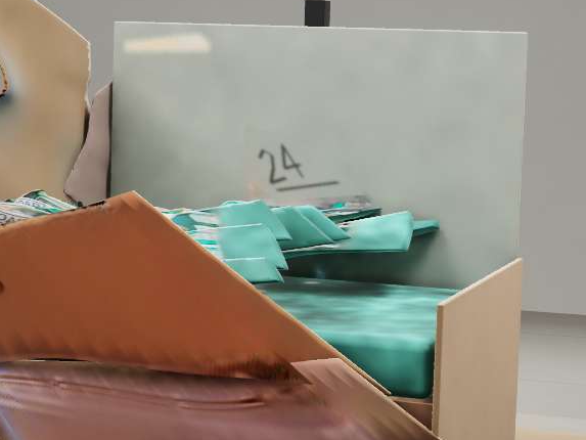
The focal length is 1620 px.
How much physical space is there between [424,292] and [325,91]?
198 millimetres

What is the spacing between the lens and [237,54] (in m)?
1.437

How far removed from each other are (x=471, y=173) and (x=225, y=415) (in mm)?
351

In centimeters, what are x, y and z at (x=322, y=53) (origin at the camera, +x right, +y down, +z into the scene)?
(2.6, -14.5, 141.2)

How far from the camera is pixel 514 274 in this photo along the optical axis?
1.343 meters

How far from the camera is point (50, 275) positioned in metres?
1.166

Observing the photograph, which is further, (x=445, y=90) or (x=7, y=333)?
(x=445, y=90)

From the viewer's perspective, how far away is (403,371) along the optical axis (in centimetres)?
112.5

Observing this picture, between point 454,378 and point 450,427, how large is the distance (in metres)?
0.035

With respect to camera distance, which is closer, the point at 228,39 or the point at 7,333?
the point at 7,333

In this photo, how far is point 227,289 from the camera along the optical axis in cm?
113.6

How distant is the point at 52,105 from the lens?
1399 mm

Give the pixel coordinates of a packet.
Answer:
[330,213]

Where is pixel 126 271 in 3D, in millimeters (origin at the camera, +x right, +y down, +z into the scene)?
(-118, 37, 1152)

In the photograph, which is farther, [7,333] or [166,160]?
[166,160]

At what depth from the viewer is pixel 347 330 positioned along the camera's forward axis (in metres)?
1.158

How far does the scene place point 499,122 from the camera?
1.367 m

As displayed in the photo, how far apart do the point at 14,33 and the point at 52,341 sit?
0.960 feet
